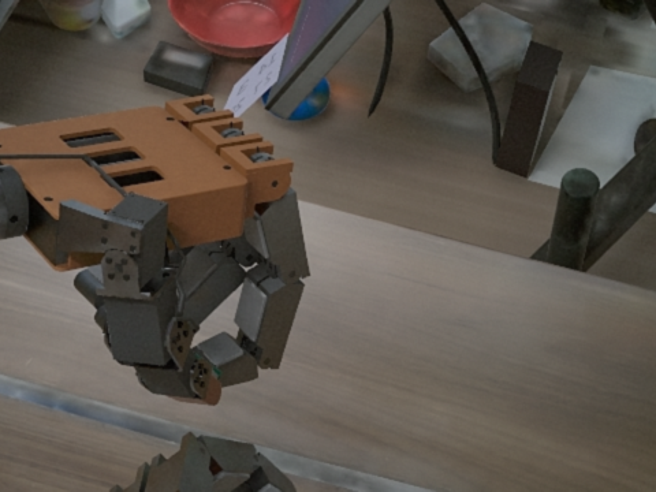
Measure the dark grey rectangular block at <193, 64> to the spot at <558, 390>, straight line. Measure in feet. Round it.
approx. 2 feet

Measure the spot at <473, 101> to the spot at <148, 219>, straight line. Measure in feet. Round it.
approx. 3 feet

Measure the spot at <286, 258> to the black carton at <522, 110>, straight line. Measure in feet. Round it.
approx. 2 feet

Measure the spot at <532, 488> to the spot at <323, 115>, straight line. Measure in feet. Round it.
approx. 2 feet

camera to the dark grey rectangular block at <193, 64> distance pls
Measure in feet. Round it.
approx. 6 feet

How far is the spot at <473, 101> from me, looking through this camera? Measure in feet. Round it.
approx. 6 feet

